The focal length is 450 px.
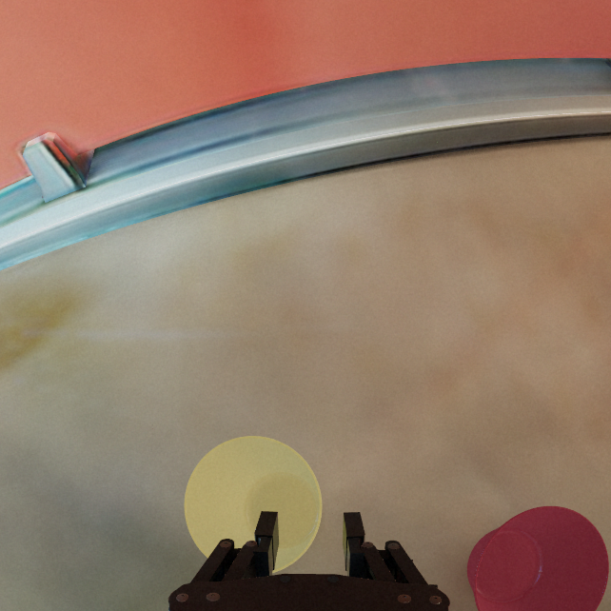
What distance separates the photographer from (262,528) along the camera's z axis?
0.17 metres

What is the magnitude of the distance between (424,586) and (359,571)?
0.119ft

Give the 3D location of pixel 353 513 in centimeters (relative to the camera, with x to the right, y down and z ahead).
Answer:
(2.1, 9.1, 18.1)

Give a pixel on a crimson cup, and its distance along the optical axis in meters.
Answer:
[532, 556], 0.240 meters

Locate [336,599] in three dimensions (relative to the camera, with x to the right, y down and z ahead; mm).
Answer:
(9, 91, 118)

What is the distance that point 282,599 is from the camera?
4.65 inches

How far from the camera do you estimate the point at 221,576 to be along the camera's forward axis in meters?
0.15

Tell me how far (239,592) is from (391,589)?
0.05 m

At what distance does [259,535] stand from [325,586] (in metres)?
0.05

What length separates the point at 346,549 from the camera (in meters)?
0.16

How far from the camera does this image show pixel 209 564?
0.467 ft

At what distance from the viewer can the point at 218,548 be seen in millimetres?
154

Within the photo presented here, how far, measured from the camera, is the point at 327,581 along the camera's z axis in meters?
0.13

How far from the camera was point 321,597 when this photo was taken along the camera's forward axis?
0.12 metres
